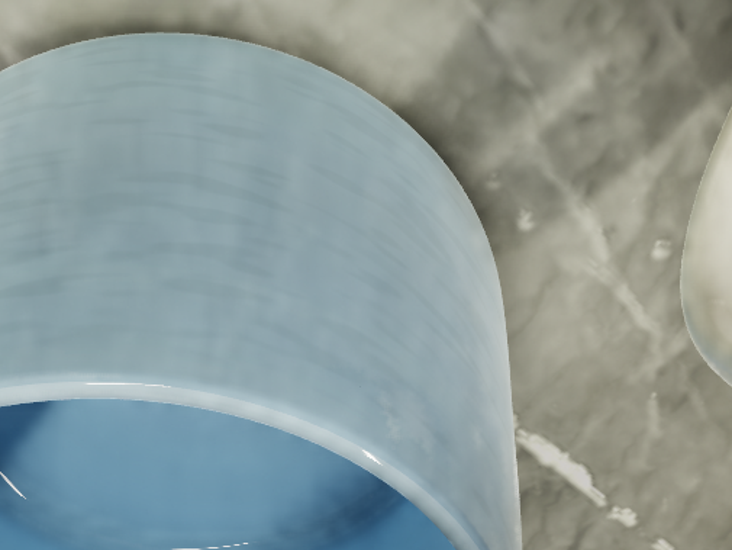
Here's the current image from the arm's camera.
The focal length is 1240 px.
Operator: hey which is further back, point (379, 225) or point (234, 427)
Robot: Point (234, 427)
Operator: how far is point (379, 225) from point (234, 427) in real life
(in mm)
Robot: 72 mm
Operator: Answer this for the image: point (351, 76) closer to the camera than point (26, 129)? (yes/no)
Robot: No
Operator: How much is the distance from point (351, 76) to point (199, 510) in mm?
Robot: 85 mm
